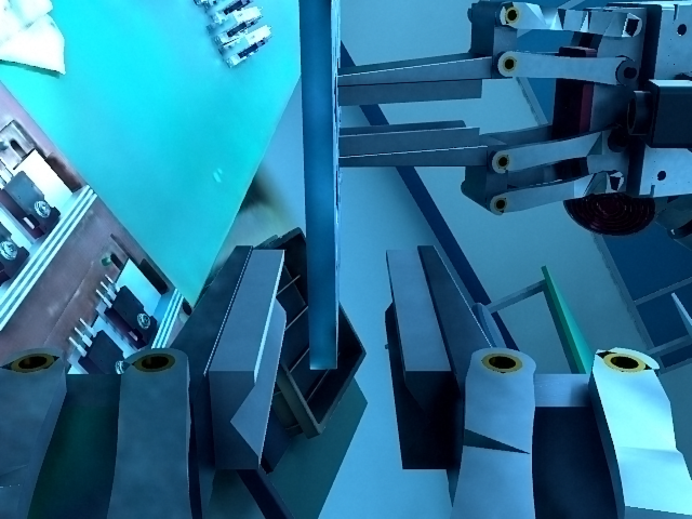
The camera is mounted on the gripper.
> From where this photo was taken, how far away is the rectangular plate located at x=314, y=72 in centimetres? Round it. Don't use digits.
Nineteen centimetres
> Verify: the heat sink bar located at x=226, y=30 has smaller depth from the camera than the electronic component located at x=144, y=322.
No
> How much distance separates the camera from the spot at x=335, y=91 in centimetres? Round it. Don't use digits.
Twenty-five centimetres
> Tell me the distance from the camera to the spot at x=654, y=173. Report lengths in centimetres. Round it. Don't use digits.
Thirty-two centimetres
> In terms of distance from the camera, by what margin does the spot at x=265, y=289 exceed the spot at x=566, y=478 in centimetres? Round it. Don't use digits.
Four centimetres
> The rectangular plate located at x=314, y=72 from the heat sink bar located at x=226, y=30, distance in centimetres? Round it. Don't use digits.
Fifty-two centimetres
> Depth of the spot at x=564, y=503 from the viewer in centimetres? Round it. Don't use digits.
Eleven centimetres
